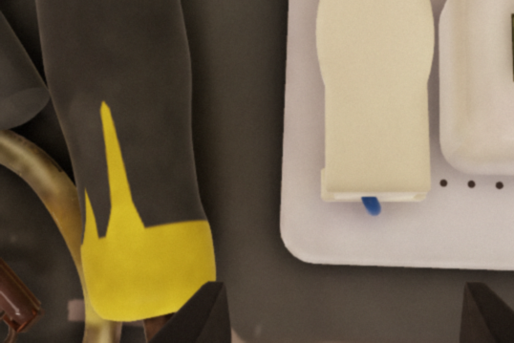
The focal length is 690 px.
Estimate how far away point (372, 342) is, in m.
0.18
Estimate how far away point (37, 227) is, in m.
0.19
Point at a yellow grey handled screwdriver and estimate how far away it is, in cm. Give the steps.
Position in the image: (115, 113)
Edge pixels: (57, 117), (190, 99)
Apparent size = √((190 - 57)² + (117 - 99)²) = 134 px
Actual size ≈ 3.3 cm
Depth = focal length × actual size / apparent size = 690 × 3.3 / 134 = 17.0 cm
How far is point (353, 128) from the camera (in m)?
0.14
